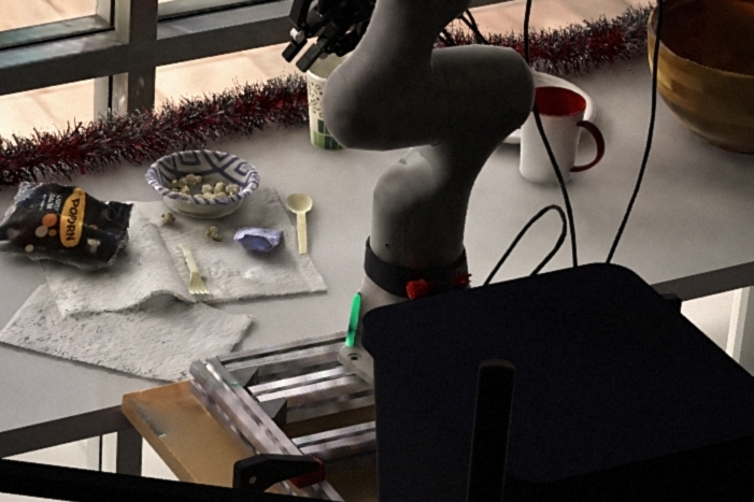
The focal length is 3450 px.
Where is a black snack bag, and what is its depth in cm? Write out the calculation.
Pixel: (65, 214)
Endpoints: (5, 213), (128, 238)
Size in the image = sqrt((128 - 5)^2 + (238 - 213)^2) = 126 px
Real size ≈ 16.3 cm
Distance from the camera = focal length * real size / size in the image = 3450 * 16.3 / 126 = 446.3 cm
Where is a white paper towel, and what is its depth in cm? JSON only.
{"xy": [165, 329], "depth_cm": 432.3}
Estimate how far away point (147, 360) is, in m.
4.26
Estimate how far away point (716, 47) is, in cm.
492.6
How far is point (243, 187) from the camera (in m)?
4.62
